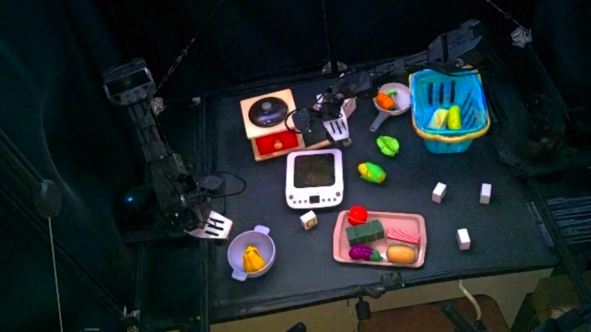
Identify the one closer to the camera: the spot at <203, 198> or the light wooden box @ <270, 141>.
spot at <203, 198>
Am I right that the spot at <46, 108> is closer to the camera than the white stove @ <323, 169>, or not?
Yes
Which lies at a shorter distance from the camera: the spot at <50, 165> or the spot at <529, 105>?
spot at <50, 165>
